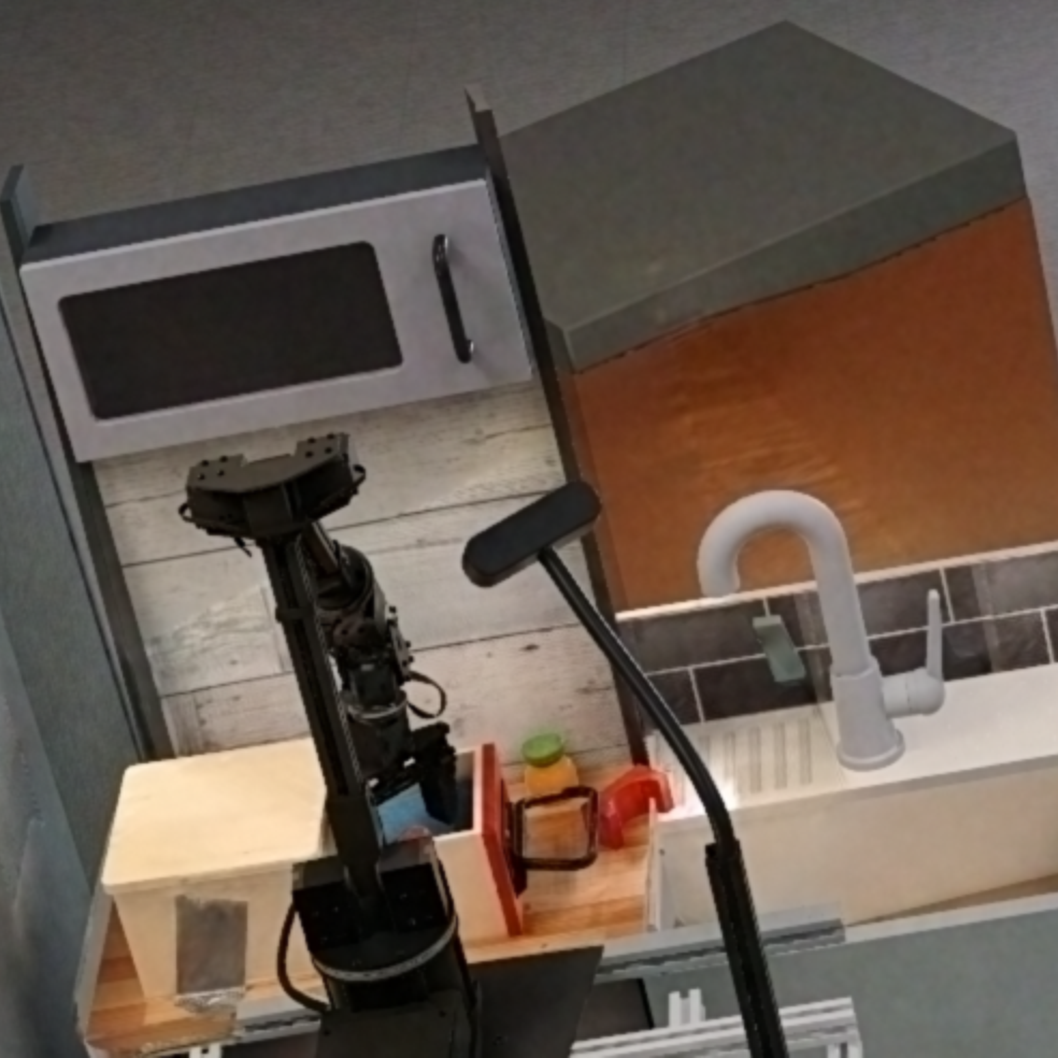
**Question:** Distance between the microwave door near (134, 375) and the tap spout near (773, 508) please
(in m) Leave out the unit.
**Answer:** 0.44

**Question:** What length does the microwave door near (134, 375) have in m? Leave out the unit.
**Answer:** 0.32

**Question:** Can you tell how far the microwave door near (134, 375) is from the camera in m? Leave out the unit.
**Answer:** 2.85

